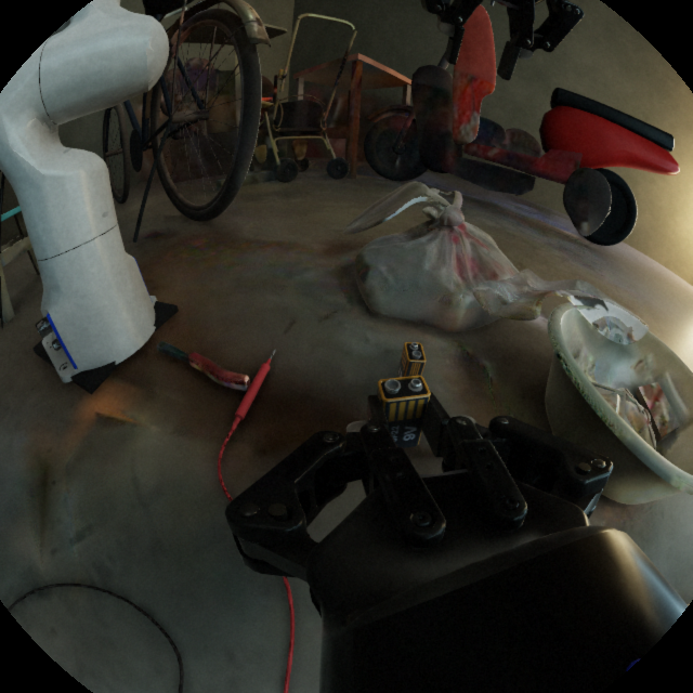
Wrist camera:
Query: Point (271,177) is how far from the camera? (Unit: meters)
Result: 1.322 metres
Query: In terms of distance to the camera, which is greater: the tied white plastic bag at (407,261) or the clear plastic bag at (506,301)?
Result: the tied white plastic bag
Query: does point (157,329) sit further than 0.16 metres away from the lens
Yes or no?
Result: yes
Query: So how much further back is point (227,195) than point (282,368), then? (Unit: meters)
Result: 0.281 metres
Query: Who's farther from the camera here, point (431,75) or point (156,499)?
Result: point (431,75)
